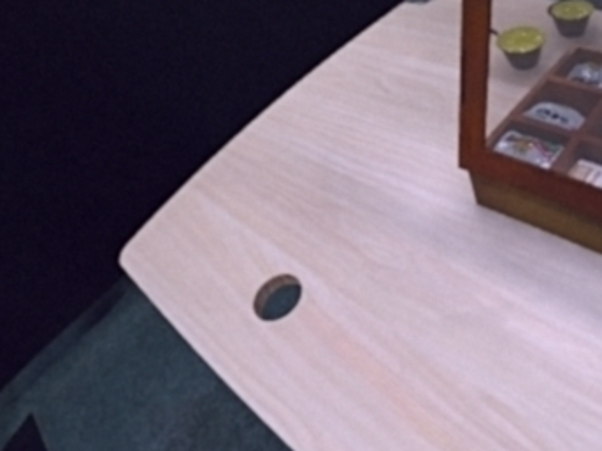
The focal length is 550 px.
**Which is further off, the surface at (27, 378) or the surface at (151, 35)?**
I'd go with the surface at (27, 378).

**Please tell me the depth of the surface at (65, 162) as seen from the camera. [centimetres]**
Approximately 130 centimeters.

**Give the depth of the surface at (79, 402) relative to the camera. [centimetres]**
About 145 centimeters from the camera.

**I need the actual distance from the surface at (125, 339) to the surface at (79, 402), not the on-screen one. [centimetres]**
It comes to 23 centimeters.

